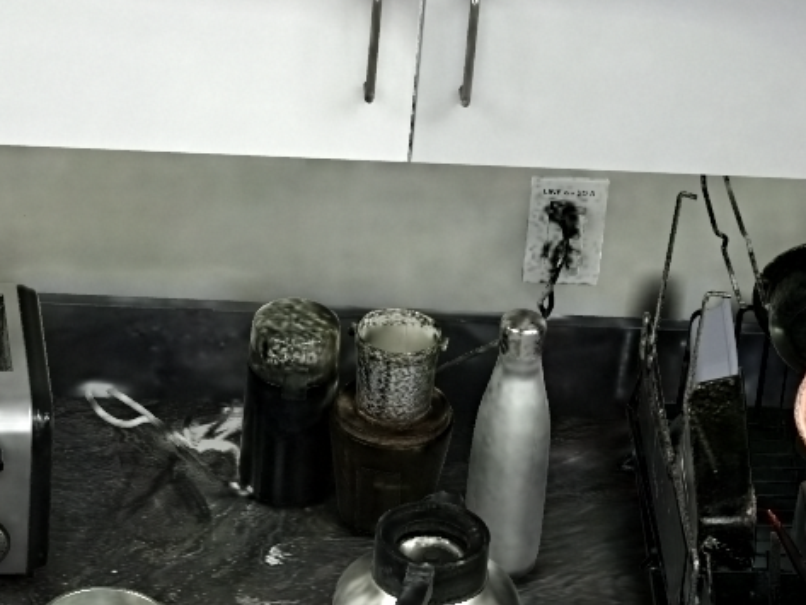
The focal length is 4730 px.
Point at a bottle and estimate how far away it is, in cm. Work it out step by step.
Location: (512, 471)
Edge pixels: (470, 461), (546, 468)
Size in pixels = sqrt((546 - 470)^2 + (468 - 461)^2) = 76 px
True size: about 6.8 cm
Depth = focal length * true size / size in pixels = 4730 * 6.8 / 76 = 423.2 cm
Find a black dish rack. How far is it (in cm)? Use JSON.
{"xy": [655, 517], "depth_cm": 433.9}
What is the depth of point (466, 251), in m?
4.425
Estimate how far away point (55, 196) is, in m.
4.390
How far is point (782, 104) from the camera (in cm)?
396.7
